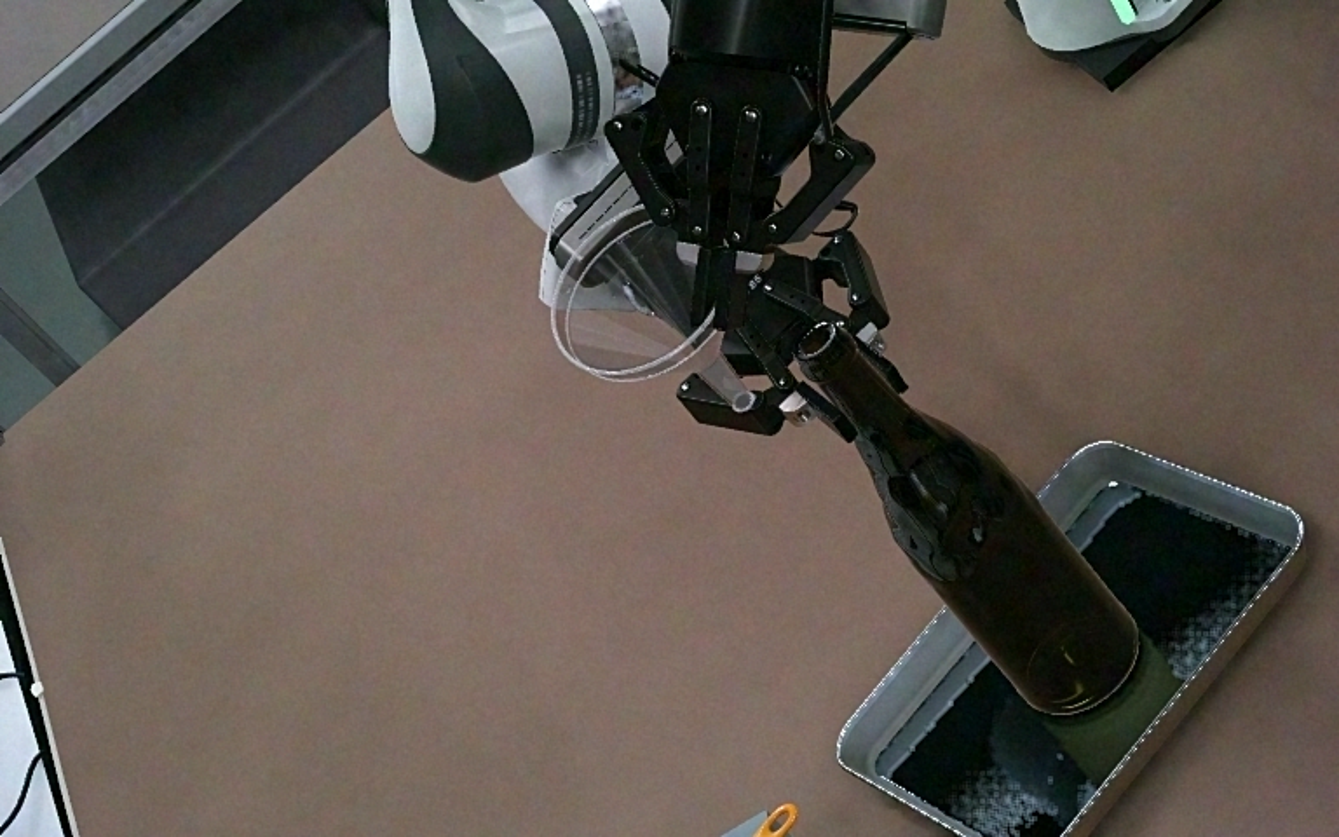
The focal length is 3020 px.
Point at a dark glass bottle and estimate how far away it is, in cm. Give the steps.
Location: (1045, 583)
Edges: (905, 556), (1009, 468)
Size in pixels = √((1009 - 905)² + (556 - 468)²) = 136 px
Physical size ≈ 7.6 cm
Depth = focal length × physical size / size in pixels = 3020 × 7.6 / 136 = 168.8 cm
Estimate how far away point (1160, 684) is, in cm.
172.9
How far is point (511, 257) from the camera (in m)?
2.498
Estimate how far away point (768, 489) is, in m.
2.076
